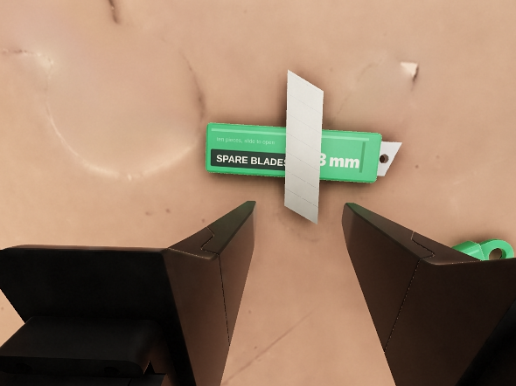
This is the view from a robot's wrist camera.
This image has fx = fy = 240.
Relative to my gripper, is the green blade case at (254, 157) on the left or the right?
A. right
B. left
B
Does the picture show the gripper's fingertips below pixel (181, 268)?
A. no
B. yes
A
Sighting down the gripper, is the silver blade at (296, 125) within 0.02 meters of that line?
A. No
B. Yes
A
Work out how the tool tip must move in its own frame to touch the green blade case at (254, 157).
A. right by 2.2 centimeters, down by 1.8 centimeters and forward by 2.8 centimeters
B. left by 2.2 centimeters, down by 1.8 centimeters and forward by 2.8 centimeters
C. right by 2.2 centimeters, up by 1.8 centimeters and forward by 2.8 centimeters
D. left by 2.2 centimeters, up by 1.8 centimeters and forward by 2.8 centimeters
D
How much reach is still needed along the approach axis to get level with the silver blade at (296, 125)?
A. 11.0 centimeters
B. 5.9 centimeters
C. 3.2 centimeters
C
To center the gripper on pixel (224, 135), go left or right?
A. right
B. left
B
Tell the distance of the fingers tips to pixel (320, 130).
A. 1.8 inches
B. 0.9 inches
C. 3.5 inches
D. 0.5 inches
A
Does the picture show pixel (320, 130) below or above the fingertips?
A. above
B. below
A
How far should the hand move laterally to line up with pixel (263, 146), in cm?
left by 1.8 centimeters
